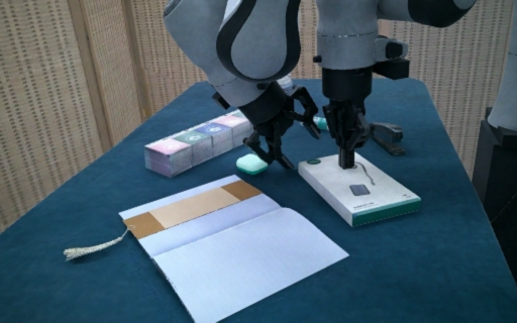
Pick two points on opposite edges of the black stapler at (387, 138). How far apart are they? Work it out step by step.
True size ~ 5.6 cm
Opposite edges: (387, 152), (389, 123)
Size in the image = sqrt((389 - 387)**2 + (152 - 123)**2) = 29 px
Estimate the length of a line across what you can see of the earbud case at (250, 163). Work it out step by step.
True size ~ 5.3 cm
Opposite edges: (238, 158), (265, 169)
Size in the image = sqrt((265 - 238)**2 + (169 - 158)**2) = 29 px
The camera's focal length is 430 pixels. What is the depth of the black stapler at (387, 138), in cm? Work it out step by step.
Distance from the camera = focal length * true size / size in the image = 430 * 5.6 / 29 = 83.0 cm
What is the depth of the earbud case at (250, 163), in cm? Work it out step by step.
Distance from the camera = focal length * true size / size in the image = 430 * 5.3 / 29 = 78.6 cm
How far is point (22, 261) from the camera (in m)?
0.578
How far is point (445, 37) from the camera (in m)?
1.664
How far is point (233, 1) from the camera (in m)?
0.522
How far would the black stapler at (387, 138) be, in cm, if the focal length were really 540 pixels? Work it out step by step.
Distance from the camera = focal length * true size / size in the image = 540 * 5.6 / 29 = 104.3 cm
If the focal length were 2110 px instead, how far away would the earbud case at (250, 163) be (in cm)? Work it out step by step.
Distance from the camera = focal length * true size / size in the image = 2110 * 5.3 / 29 = 385.6 cm
